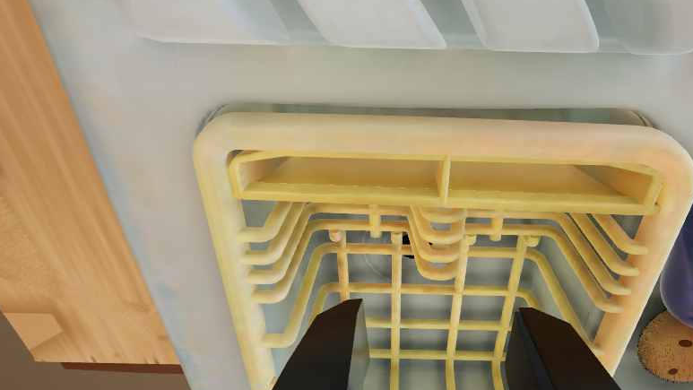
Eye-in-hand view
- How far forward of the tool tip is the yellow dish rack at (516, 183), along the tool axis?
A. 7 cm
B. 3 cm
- B
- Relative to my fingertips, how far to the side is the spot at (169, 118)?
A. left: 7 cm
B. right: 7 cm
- A
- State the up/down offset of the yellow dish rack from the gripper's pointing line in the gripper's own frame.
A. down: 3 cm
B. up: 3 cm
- B
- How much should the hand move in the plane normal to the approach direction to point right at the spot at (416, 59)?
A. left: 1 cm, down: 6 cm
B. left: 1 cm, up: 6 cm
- B
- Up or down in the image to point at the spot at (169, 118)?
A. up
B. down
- A
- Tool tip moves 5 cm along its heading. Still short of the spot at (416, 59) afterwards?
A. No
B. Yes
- A
